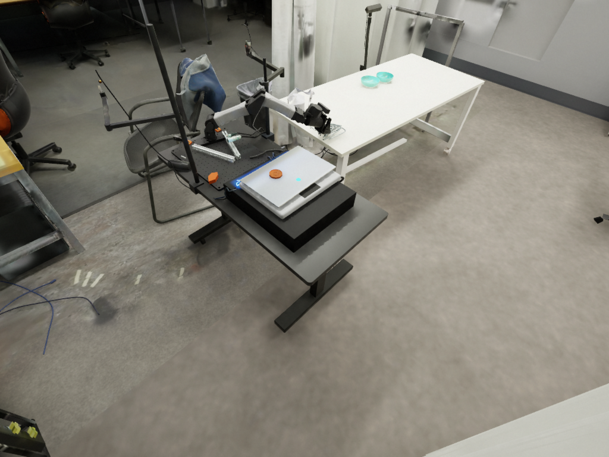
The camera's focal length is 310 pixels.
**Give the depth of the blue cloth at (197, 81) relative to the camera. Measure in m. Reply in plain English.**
1.92 m.

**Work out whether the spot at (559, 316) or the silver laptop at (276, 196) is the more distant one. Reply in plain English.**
The spot at (559, 316) is more distant.

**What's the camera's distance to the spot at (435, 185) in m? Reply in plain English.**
Depth: 2.87 m.

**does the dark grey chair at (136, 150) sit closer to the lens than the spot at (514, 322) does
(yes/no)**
no

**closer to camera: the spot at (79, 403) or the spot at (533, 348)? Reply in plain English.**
The spot at (79, 403) is in front.

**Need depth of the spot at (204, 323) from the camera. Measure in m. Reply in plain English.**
Approximately 1.89 m.

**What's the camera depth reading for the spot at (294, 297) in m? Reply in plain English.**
2.03 m from the camera.

